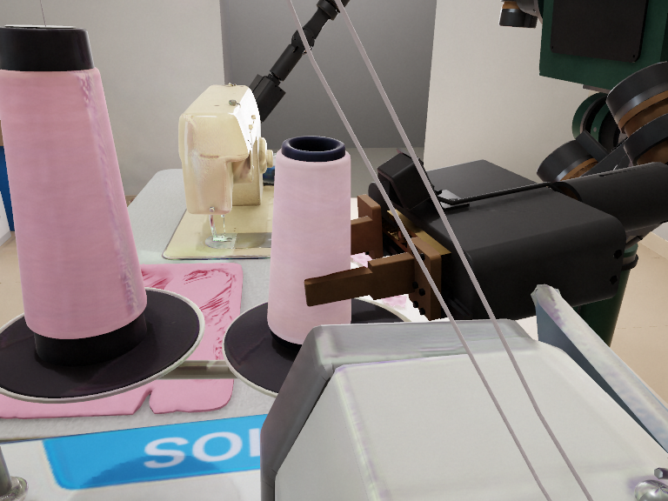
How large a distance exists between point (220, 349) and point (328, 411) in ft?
1.440

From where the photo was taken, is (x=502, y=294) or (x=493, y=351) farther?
(x=502, y=294)

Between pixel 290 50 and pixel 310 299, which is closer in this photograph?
pixel 310 299

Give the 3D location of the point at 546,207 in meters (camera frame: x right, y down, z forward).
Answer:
(0.118, -0.024, 0.299)

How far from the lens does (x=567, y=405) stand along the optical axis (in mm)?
173

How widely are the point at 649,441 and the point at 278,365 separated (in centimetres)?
18.6

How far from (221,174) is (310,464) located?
65.7 centimetres

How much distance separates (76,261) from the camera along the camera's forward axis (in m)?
0.274

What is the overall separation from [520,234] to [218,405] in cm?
35.5

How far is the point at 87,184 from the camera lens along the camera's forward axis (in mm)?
267

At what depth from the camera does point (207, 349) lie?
1.951 feet

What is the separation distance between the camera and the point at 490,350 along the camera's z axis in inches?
7.88

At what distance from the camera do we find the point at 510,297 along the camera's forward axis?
26.8 cm

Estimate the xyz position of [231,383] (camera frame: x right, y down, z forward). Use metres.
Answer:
(-0.104, 0.135, 0.547)

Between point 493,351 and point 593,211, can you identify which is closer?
point 493,351

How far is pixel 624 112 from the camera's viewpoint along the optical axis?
390mm

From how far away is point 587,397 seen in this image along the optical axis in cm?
17.8
